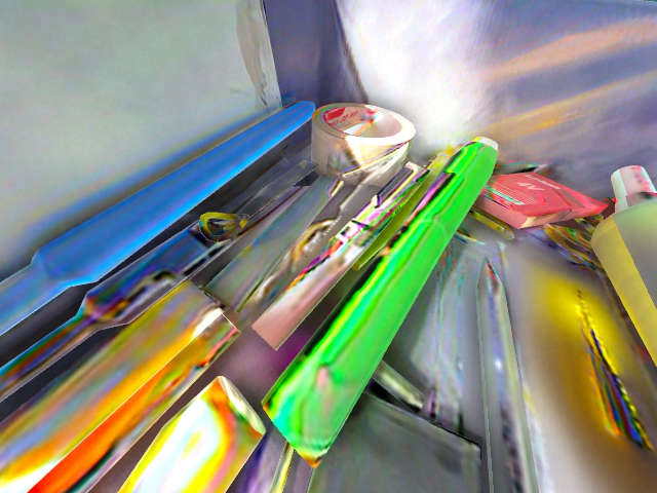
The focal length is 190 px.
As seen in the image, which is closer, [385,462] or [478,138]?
[385,462]

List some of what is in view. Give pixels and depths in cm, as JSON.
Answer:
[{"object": "tape roll", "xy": [348, 152], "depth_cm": 8.6}, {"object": "red battery", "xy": [518, 209], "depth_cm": 7.3}, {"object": "slender pointed rod", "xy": [522, 471], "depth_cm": 3.6}]

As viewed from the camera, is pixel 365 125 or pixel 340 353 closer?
pixel 340 353

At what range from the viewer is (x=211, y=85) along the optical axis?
0.07 meters

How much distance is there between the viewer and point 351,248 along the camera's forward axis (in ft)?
0.20

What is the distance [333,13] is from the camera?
0.10 metres

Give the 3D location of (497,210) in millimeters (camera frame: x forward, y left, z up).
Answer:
(76, -66, 14)

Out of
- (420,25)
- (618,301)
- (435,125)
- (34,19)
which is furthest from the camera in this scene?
(435,125)

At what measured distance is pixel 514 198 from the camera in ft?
0.26

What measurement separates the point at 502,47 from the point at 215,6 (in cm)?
11.3

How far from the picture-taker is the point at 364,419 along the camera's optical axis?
0.04m

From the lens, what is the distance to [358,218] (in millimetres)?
68

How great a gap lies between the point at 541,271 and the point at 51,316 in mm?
156

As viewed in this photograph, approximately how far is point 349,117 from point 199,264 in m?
0.11

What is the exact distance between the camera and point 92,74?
0.142 ft

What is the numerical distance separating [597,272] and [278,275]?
11.9cm

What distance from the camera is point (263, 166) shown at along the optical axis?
104 millimetres

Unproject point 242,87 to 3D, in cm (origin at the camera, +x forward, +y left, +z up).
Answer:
(7.4, 3.3, 6.0)
